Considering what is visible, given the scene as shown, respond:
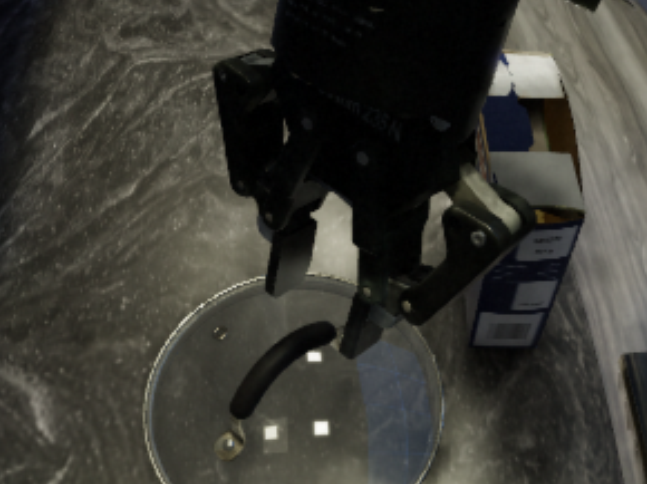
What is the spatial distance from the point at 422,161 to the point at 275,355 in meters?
0.139

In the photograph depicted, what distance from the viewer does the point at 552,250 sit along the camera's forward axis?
32.5 cm

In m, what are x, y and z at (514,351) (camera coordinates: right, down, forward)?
(0.113, 0.062, 0.411)

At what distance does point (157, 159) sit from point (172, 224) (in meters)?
0.063

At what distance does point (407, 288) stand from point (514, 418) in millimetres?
167

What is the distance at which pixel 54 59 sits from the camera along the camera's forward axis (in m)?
0.597

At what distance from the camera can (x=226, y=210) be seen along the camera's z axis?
1.579 feet

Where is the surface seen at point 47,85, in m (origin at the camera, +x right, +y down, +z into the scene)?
(-0.230, -0.139, 0.576)

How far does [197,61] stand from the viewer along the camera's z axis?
57.5cm

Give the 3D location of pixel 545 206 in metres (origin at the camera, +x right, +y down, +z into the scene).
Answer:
(0.096, -0.017, 0.305)

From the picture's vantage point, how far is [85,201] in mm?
495

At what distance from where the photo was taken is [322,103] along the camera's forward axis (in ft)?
0.835

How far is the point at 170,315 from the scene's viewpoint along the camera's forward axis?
1.431 ft

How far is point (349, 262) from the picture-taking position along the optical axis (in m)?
0.452

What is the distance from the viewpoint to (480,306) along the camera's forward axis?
0.373 meters
